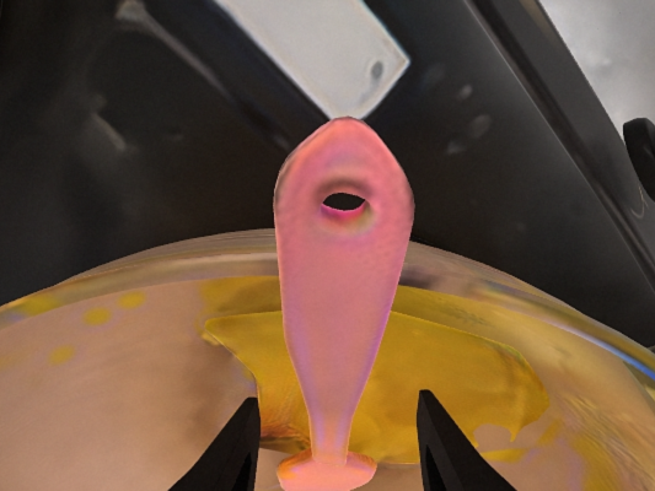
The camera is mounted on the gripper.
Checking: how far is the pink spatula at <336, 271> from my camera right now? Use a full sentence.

The pink spatula at <336, 271> has a depth from the camera of 2.6 inches.

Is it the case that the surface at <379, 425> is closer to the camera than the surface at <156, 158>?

No.

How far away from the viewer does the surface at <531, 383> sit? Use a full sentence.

The distance from the camera to the surface at <531, 383> is 7.7 inches.

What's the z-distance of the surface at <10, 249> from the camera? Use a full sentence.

Judging by eye, the surface at <10, 249> is 8.8 inches from the camera.

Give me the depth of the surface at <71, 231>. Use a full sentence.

The distance from the camera to the surface at <71, 231> is 8.6 inches.

